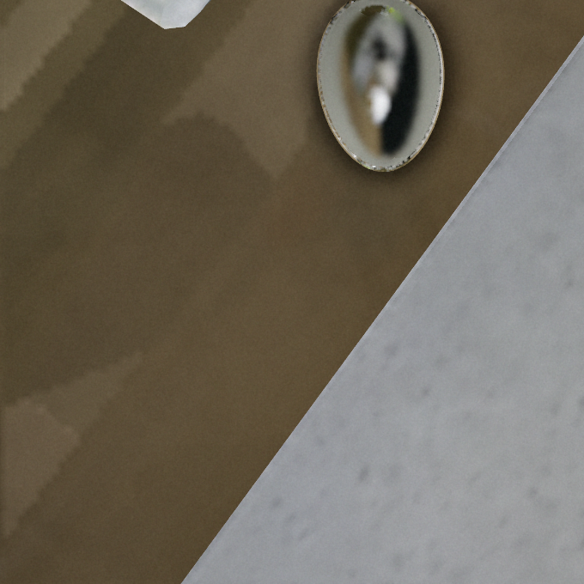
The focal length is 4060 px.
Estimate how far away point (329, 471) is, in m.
0.928
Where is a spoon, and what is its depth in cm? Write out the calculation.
Position in the image: (364, 89)
Edges: (329, 22), (430, 22)
Size in the image = 430 − 329 = 101 px
Real size ≈ 2.8 cm
Distance = focal length × real size / size in the image = 4060 × 2.8 / 101 = 112.6 cm
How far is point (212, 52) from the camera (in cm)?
111.7
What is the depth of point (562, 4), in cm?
111.8
